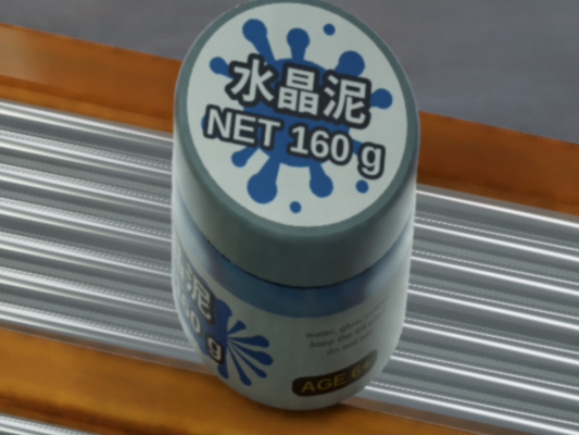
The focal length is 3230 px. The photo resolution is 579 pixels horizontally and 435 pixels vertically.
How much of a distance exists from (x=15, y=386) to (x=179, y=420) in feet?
0.125

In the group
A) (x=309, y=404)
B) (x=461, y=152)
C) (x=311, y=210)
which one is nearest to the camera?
(x=311, y=210)

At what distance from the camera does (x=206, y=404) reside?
0.728 metres

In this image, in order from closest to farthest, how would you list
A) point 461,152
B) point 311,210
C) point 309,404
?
point 311,210, point 309,404, point 461,152

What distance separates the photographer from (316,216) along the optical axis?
675mm

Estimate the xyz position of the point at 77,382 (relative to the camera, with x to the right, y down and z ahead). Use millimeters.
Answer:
(-48, 37, 730)

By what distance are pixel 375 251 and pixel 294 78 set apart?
42mm

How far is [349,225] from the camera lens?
674mm

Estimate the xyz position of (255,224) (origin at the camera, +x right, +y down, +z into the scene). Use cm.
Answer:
(-0.7, 0.1, 67.3)

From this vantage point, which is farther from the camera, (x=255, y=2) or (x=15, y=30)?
(x=15, y=30)

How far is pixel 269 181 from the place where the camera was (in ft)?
2.230

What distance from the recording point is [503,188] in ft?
2.509

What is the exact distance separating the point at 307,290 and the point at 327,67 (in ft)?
0.161

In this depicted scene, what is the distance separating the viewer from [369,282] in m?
0.693

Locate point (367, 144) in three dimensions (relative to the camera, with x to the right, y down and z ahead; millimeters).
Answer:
(17, -16, 686)

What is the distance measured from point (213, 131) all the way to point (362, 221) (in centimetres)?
3.9

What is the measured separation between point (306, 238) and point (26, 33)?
13.9 centimetres

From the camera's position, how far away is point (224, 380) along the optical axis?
72.7cm

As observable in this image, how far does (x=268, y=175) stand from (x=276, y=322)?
35 millimetres

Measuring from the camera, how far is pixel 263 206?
0.676 m

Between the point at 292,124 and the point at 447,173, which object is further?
the point at 447,173

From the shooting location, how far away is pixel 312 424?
726 millimetres
